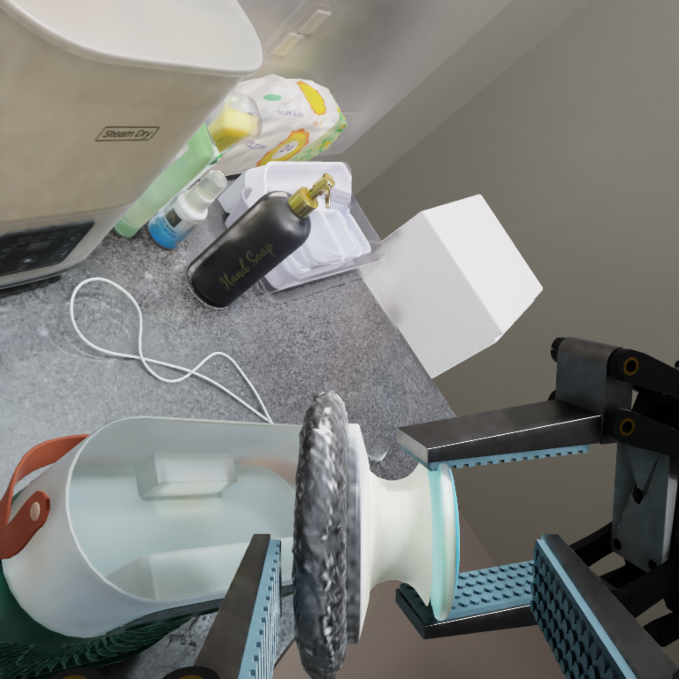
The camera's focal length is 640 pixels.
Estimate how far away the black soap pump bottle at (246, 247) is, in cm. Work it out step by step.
True span ~ 6.8 cm
Endpoints: (229, 227), (268, 272)
Span in the image = sqrt((268 - 229)**2 + (272 - 227)**2) = 60 px
Distance from the camera = focal length * true span / span in the image = 640 * 6.8 / 60 = 72.5 cm
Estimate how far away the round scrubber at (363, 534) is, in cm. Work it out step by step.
True span ~ 4.9 cm
Endpoints: (293, 534), (459, 534)
Span in the image = 459 - 293 = 166 px
Distance from the camera = focal length * true span / span in the image = 640 * 4.9 / 166 = 18.9 cm
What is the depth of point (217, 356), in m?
0.741
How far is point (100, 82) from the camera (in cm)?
38.1
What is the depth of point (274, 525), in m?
0.418
